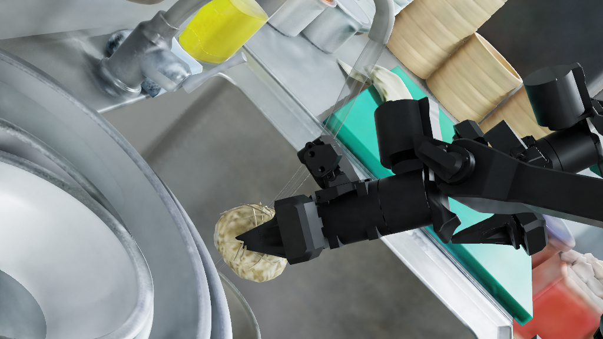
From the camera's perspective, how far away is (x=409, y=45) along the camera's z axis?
1.836m

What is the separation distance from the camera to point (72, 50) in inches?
31.32

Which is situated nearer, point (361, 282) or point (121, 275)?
point (121, 275)

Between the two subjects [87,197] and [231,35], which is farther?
[231,35]

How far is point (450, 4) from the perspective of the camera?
1.794 metres

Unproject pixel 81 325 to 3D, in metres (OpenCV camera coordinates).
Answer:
(-0.115, 0.082, 0.441)

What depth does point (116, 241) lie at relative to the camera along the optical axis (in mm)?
464

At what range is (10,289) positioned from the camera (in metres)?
0.451

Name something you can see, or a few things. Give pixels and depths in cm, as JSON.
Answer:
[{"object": "curved tap spout", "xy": [128, 59], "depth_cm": 79.3}]

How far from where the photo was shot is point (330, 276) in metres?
1.081

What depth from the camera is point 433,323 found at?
3.476 feet

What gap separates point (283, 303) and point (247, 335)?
0.094 m

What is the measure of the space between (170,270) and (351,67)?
3.223 feet

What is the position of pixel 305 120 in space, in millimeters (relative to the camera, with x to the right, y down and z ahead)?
(6, -66, 1132)

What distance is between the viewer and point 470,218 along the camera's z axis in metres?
1.268

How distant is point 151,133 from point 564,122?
0.485 meters

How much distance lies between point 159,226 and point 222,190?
1.911ft

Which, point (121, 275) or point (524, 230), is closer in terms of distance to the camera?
point (121, 275)
